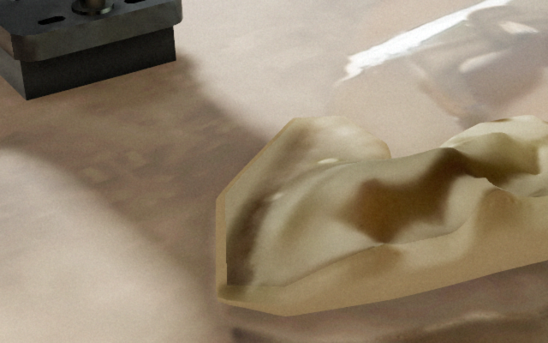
1. Measure the crumpled olive-brown rag at pixel [364, 204] to the spot at pixel [523, 223], straight line. Give it in cm.
About 4.3cm.
2. quick q: the spot at pixel [495, 208] under 20cm from the cam? (Y/N)
N.
3. Tell me the distance between the camera and the crumpled olive-brown rag at pixel [364, 204]. Give it in cm.
About 30.4cm.
4. I'd like to know the distance between the spot at pixel [121, 51] and the spot at pixel [327, 240]. Give it in cm.
About 16.6cm.
5. The spot at pixel [497, 205] — depth (cm)?
About 29.9cm.
